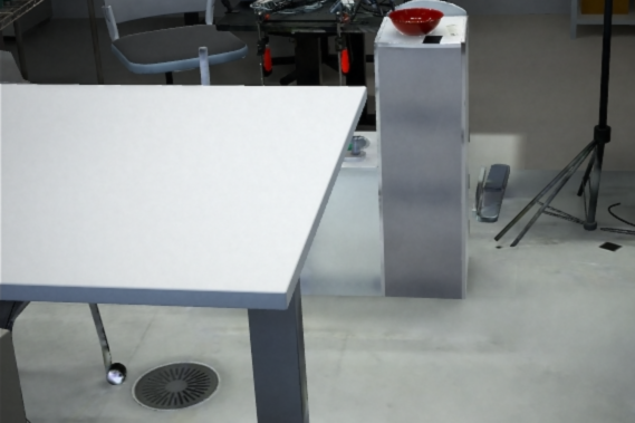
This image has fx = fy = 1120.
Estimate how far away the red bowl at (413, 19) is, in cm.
312.7
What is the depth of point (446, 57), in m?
3.13
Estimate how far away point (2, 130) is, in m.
1.84
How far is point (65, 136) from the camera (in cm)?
180.2
